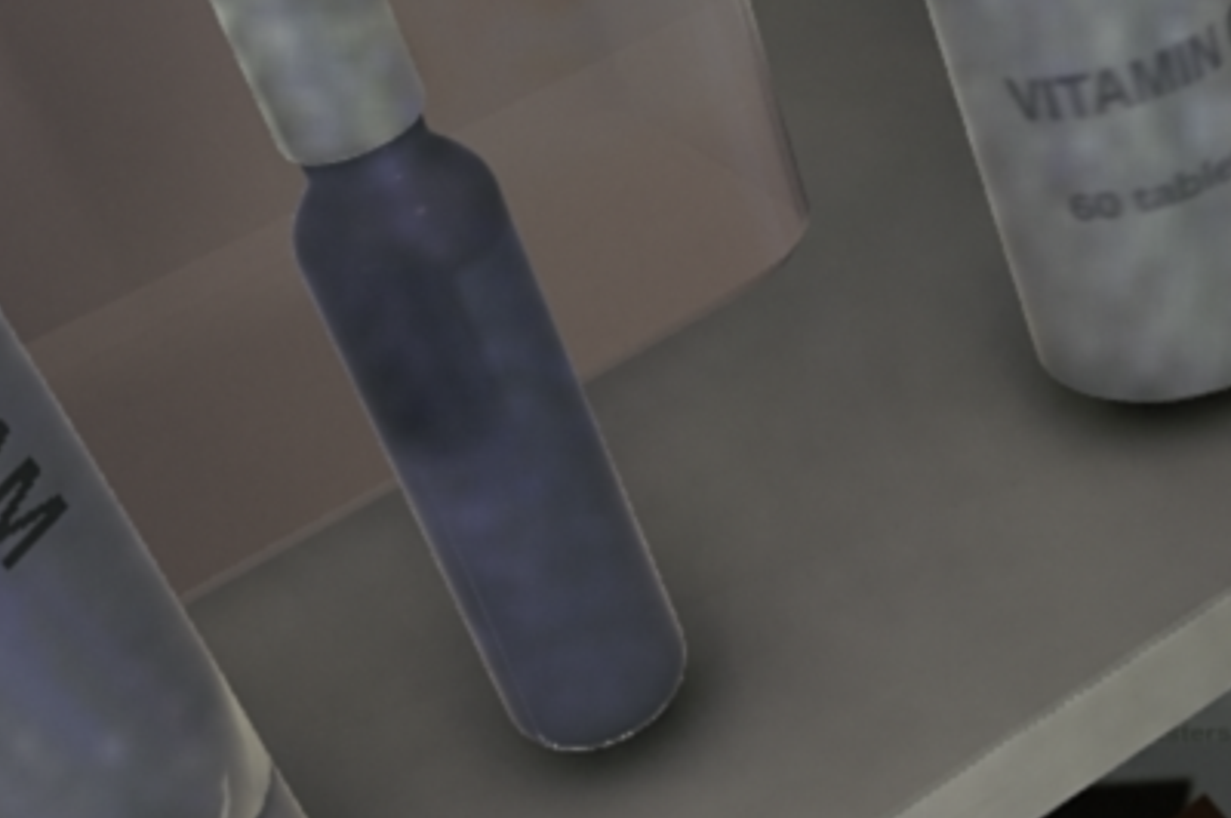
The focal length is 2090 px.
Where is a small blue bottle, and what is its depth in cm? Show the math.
Pixel: (512, 392)
Edge pixels: (397, 478), (587, 399)
Apparent span = √((587 - 397)² + (478 - 399)²) = 206 px
True span ≈ 2.7 cm
Depth = focal length · true span / apparent span = 2090 · 2.7 / 206 = 27.4 cm
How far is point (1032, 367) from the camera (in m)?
0.35
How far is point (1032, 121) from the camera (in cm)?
30.0
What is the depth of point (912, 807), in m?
0.27
